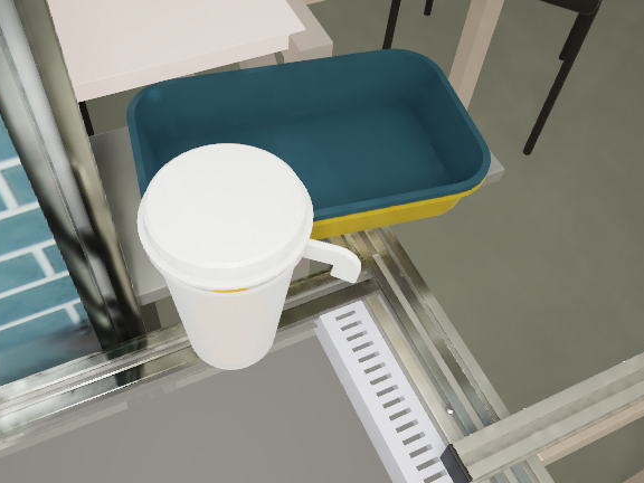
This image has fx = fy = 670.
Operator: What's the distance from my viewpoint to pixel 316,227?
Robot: 59.9 cm
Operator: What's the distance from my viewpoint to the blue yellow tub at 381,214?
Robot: 61.1 cm
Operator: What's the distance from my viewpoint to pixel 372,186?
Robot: 66.6 cm
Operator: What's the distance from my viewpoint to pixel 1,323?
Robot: 50.9 cm
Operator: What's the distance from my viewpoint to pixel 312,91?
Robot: 70.5 cm
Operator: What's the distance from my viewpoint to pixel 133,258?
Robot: 61.0 cm
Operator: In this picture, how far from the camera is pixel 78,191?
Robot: 43.5 cm
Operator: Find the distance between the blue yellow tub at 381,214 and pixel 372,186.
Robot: 6.3 cm
